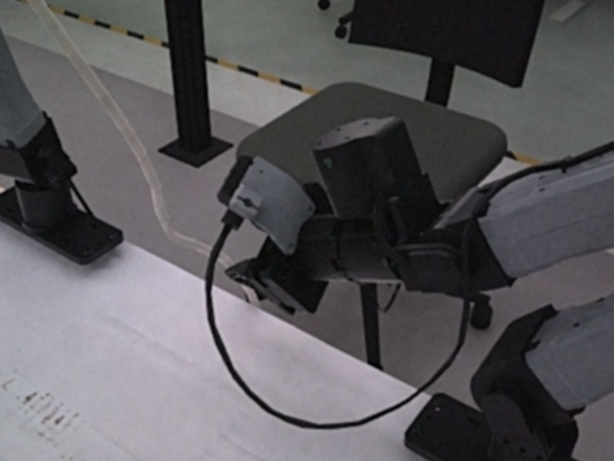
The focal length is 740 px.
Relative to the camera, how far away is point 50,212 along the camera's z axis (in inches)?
34.42

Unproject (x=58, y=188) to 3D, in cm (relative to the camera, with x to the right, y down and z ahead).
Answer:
(-28.9, -4.9, 84.9)

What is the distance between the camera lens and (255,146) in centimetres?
153.8

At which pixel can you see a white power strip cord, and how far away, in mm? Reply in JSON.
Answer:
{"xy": [110, 104], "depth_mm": 549}

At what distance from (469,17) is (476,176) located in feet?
1.207

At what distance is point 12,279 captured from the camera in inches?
33.84

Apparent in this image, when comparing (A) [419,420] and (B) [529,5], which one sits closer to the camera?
(A) [419,420]

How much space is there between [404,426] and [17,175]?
500 millimetres

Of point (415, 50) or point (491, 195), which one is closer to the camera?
point (491, 195)

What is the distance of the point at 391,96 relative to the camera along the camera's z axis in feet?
5.688

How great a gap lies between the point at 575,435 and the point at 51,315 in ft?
1.800

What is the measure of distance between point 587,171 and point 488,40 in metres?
1.214

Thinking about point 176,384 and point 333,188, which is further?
point 176,384

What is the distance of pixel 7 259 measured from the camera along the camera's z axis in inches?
35.03

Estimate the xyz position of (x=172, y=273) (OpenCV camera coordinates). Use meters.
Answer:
(-0.160, 0.052, 0.872)

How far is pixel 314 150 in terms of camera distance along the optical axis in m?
0.552

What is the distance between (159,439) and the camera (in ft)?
2.217

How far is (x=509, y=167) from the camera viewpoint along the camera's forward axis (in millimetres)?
2383
